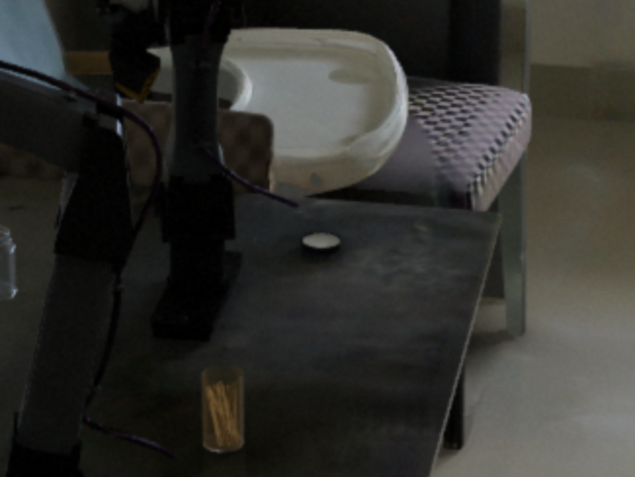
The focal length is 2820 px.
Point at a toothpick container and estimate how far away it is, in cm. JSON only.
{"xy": [227, 409], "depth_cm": 285.6}
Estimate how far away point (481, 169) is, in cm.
432.1
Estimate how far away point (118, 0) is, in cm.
330.8
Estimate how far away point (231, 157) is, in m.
3.535
